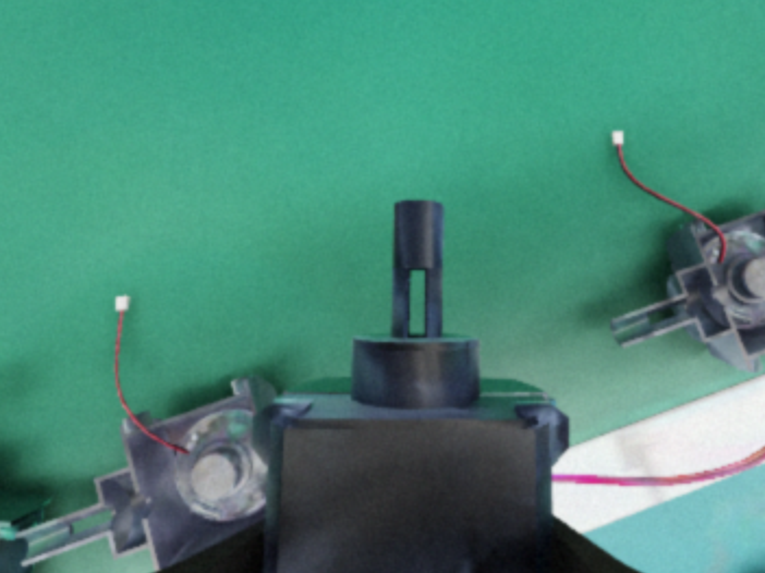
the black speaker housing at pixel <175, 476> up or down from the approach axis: down
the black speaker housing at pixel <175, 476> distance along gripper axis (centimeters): 10.0
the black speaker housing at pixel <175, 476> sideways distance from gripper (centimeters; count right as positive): -11.6
